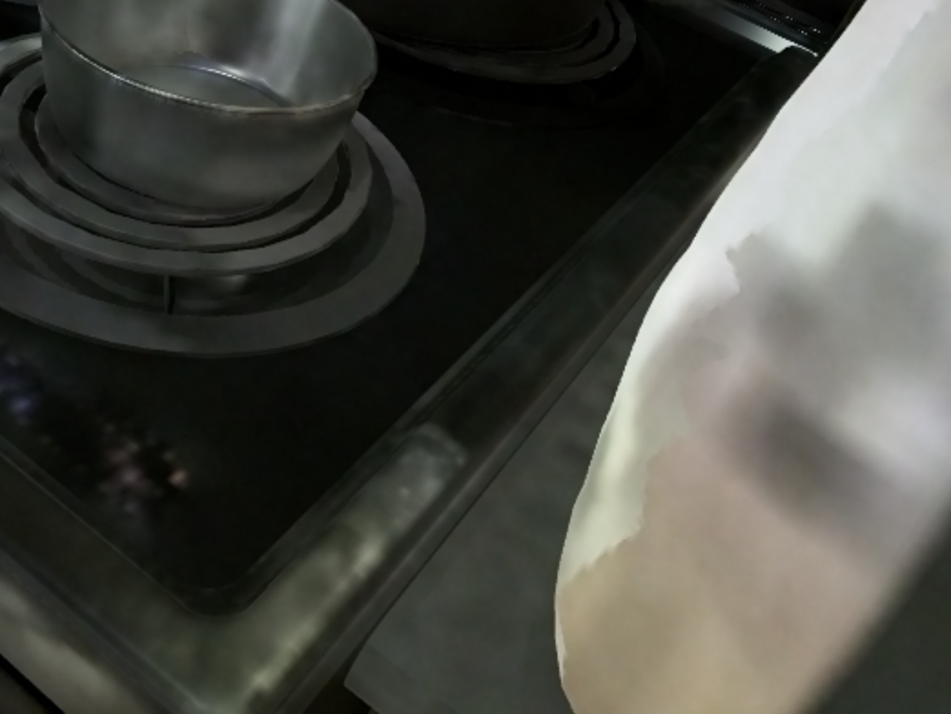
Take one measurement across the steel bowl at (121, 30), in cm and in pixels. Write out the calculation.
True size: about 9.7 cm
Edges: (42, 42), (355, 111)
Size in pixels = sqrt((355 - 42)^2 + (111 - 42)^2) = 321 px
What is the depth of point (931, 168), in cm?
19.3
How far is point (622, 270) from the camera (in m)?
0.371
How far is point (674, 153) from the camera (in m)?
0.472
